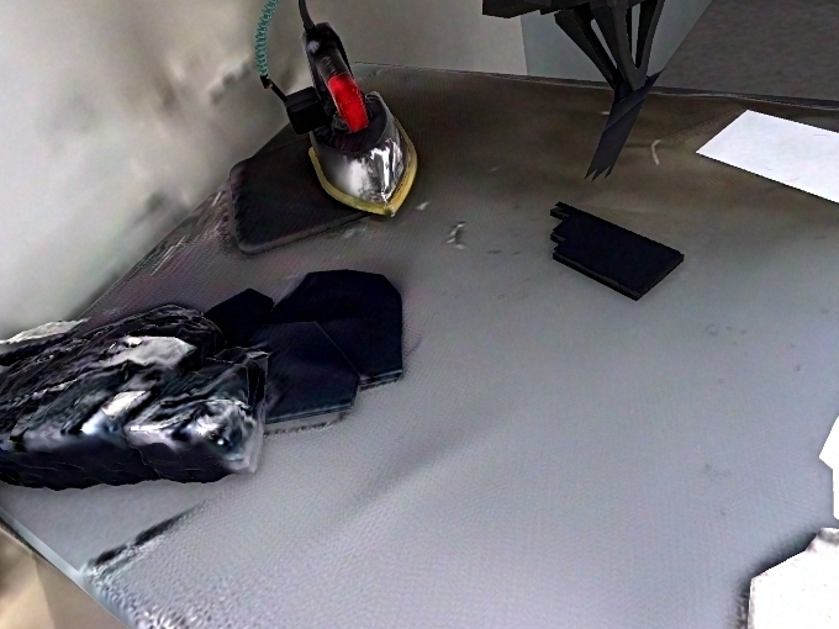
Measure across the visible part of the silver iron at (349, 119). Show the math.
Real size ~ 9.6 cm
Edge pixels: (312, 144), (381, 98)
Apparent size = sqrt((381 - 312)**2 + (144 - 98)**2) = 83 px
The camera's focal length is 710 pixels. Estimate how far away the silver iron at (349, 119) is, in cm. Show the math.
Distance from the camera = focal length * real size / apparent size = 710 * 9.6 / 83 = 82.1 cm
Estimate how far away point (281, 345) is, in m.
0.659
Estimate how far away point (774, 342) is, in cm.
53.5
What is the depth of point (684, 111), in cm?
74.8
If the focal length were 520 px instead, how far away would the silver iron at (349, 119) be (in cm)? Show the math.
Distance from the camera = focal length * real size / apparent size = 520 * 9.6 / 83 = 60.1 cm
